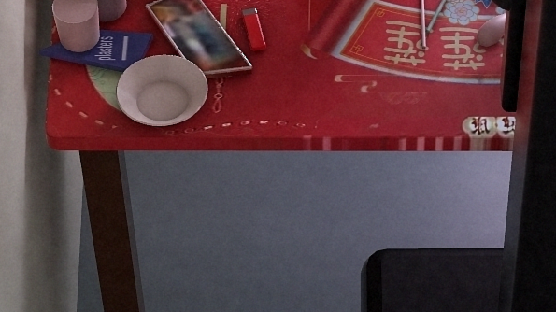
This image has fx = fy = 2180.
Input: What's the actual width of the small white dish?
Output: 14 cm
Input: How far does the small white dish lie from the point of view of this shot?
Output: 335 cm
Input: How much distance lies between the blue package at pixel (x=121, y=43) and the small white dish at pixel (x=181, y=80), point to point?
Output: 12 cm
